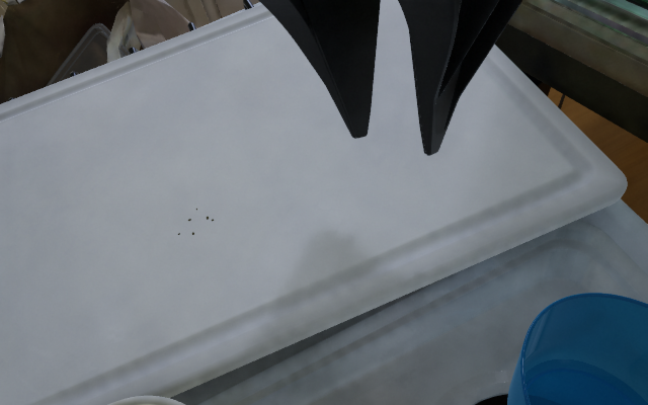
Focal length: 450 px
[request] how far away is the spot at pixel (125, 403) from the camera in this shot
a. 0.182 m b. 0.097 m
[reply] a. 0.182 m
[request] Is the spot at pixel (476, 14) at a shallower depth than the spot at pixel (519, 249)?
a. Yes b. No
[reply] a. Yes
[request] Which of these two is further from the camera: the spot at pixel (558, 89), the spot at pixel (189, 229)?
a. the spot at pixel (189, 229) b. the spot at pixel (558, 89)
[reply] b. the spot at pixel (558, 89)
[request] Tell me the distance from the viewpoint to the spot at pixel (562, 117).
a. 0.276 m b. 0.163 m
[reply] a. 0.276 m
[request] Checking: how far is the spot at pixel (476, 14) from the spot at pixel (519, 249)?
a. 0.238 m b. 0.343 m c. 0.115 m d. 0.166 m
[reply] d. 0.166 m
